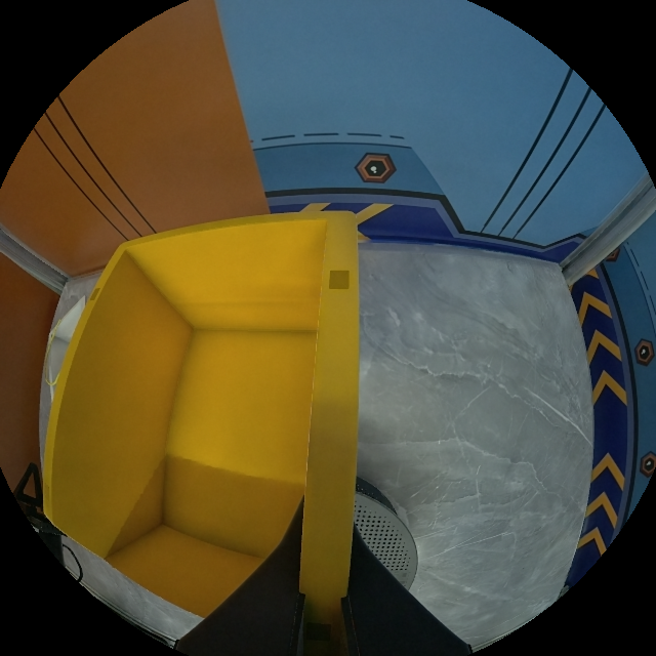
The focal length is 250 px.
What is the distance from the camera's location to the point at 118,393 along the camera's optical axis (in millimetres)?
85

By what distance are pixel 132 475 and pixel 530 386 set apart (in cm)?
41.8

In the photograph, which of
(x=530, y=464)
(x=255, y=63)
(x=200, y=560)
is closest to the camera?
(x=200, y=560)

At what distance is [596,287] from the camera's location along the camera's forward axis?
0.27 meters

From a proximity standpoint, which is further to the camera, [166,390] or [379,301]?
[379,301]

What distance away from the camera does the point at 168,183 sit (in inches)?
9.00

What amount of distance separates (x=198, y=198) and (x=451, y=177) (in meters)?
0.32

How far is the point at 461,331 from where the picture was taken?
11.13 inches

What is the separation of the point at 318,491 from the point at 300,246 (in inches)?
3.22

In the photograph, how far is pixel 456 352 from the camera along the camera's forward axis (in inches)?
10.77

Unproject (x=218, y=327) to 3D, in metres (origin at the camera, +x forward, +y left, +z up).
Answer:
(0.151, 0.072, 0.000)

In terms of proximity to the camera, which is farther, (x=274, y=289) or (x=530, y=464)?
(x=530, y=464)

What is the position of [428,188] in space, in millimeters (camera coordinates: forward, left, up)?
(255, -126, 175)

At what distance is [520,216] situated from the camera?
268mm

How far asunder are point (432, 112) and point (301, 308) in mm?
232

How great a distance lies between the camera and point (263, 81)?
133 mm

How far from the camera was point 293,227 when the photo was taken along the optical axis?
0.08m
